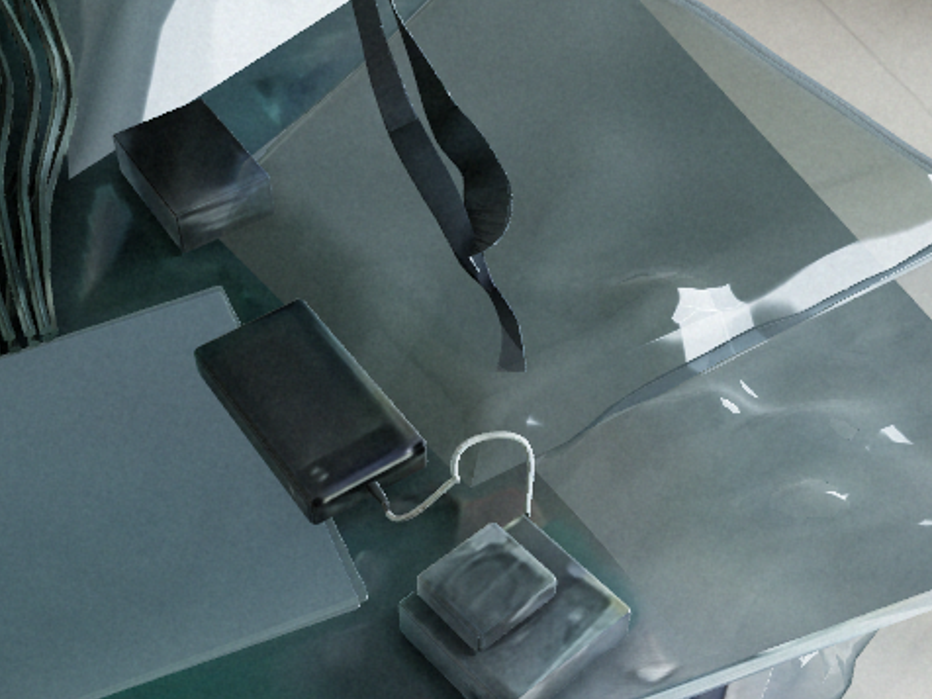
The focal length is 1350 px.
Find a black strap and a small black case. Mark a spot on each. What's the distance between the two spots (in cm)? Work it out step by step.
Black strap: at (463, 235), depth ≈ 82.3 cm
Small black case: at (185, 153), depth ≈ 98.5 cm
Gap across the image ≈ 20.1 cm
Depth gap = 98.5 − 82.3 = 16.2 cm
Distance = √(gap across the image² + depth gap²) = √(20.1² + 16.2²) = 25.8 cm
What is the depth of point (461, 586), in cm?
71.6
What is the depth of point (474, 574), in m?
0.720
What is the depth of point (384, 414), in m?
0.826
